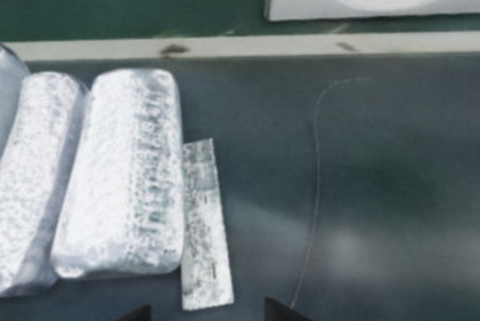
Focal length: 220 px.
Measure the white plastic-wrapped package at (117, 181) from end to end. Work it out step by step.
Physical size: about 15.9 cm
Endpoints: (117, 69), (117, 277)
Apparent size = 277 - 69 = 208 px
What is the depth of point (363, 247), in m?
0.162
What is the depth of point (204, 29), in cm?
29.1
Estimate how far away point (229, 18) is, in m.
0.299
